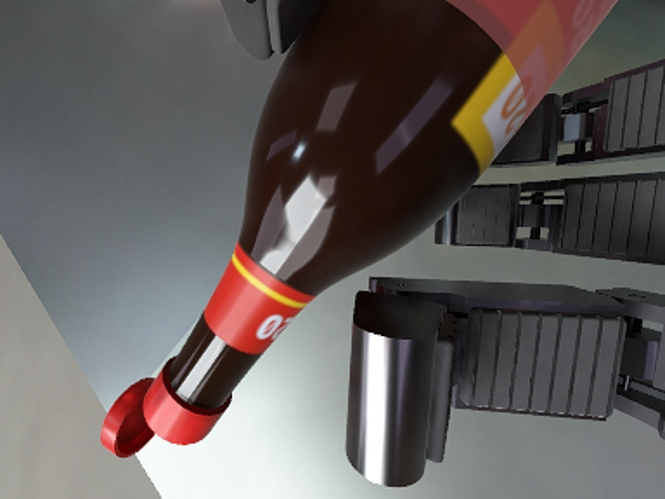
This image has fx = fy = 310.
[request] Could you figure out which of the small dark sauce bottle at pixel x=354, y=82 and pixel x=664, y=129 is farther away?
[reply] Pixel x=664, y=129 is the more distant one.
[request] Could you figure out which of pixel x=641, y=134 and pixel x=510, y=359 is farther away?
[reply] Pixel x=641, y=134 is the more distant one.
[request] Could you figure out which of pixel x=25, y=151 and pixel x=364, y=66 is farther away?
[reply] Pixel x=25, y=151 is the more distant one.
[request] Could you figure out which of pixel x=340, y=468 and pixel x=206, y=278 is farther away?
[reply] Pixel x=206, y=278 is the more distant one.
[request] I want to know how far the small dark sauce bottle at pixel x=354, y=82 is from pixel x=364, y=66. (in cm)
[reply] My estimate is 0.4 cm.
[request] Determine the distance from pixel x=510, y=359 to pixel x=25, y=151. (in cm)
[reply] About 78.1 cm apart.
